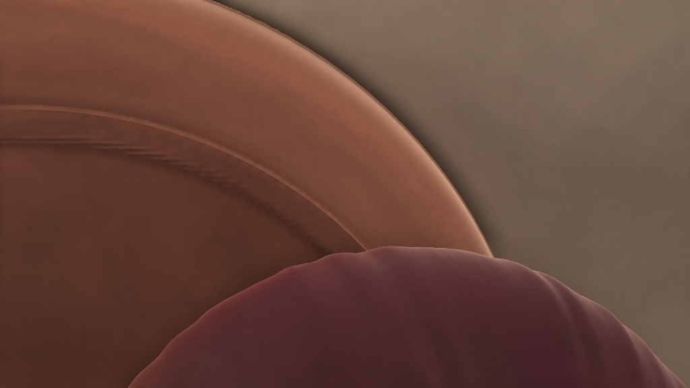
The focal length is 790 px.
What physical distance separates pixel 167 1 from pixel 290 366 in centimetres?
8.5

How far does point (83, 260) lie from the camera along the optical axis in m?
0.121

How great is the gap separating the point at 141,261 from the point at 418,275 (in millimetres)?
61

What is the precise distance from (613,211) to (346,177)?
2.90 inches

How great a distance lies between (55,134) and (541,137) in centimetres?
10.1

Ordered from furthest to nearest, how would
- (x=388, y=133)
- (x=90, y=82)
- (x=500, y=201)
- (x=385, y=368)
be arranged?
(x=500, y=201)
(x=388, y=133)
(x=90, y=82)
(x=385, y=368)

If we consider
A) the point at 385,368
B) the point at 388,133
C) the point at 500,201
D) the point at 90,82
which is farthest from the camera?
the point at 500,201

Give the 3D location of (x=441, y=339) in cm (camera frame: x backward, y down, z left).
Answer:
(-6.9, 1.3, -0.8)

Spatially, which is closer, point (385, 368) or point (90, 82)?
point (385, 368)

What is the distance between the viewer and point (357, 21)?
157 millimetres

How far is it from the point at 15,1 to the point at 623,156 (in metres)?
0.128

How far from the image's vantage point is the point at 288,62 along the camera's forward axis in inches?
5.36

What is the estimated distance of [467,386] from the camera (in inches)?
2.60

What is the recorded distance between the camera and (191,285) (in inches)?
4.94

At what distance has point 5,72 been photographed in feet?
0.384

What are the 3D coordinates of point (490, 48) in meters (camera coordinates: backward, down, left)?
(-0.165, -0.031, -0.031)

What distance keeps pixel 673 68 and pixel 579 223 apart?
4.2 cm

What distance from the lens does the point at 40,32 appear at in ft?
0.392

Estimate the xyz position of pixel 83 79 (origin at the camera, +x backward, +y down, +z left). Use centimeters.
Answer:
(-12.0, -1.7, 4.0)

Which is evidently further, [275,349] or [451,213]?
[451,213]

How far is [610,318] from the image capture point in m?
0.082

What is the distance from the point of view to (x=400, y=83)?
0.524 ft

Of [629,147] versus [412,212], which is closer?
[412,212]
